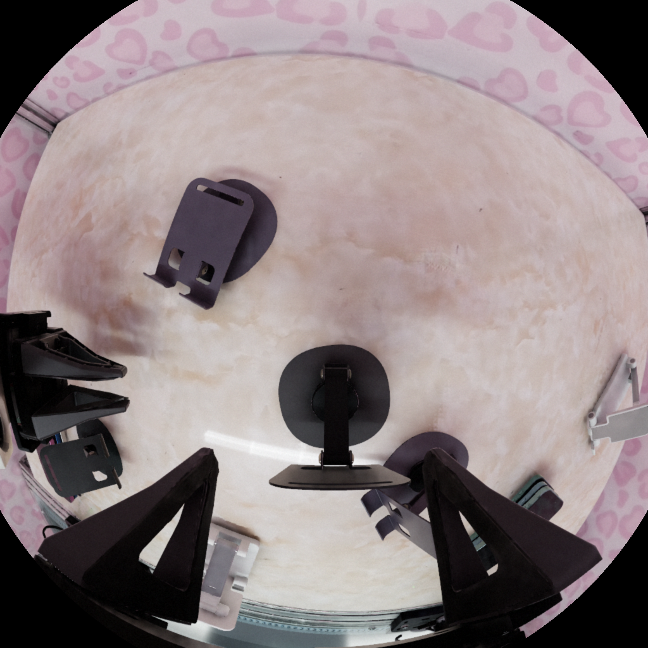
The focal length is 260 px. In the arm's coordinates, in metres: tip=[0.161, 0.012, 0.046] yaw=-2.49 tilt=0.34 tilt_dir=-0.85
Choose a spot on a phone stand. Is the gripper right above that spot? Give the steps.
Phone stand: at (318, 411)
Going straight down, the gripper lands at: (323, 398)
Gap right in the image ≈ -0.003 m
Gap up in the image ≈ -0.010 m
Image right, in the arm's axes = (cos(yaw), sin(yaw)) = (cos(-2.49), sin(-2.49)) = (-0.795, -0.606)
Image up, in the arm's axes = (-sin(yaw), cos(yaw)) = (0.606, -0.795)
Move = gap right × image right + gap up × image up = -0.003 × (-0.795, -0.606) + (-0.010) × (0.606, -0.795) = (-0.004, 0.010) m
Target = tip + move = (0.161, 0.012) + (-0.004, 0.010) = (0.157, 0.022) m
Length of the move = √((-0.004)² + 0.010²) = 0.011 m
Lined up (within 0.02 m)? 0.011 < 0.02, so yes
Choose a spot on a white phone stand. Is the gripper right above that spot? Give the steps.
White phone stand: at (597, 427)
Going straight down, the gripper lands at: (323, 398)
Gap right in the image ≈ 0.343 m
Gap up in the image ≈ -0.075 m
Image right, in the arm's axes = (cos(yaw), sin(yaw)) = (cos(-2.49), sin(-2.49)) = (-0.795, -0.606)
Image up, in the arm's axes = (-sin(yaw), cos(yaw)) = (0.606, -0.795)
Move = gap right × image right + gap up × image up = 0.343 × (-0.795, -0.606) + (-0.075) × (0.606, -0.795) = (-0.318, -0.148) m
Target = tip + move = (0.161, 0.012) + (-0.318, -0.148) = (-0.157, -0.136) m
Length of the move = √((-0.318)² + (-0.148)²) = 0.351 m
Lined up (within 0.02 m)? 0.351 ≥ 0.02, so no
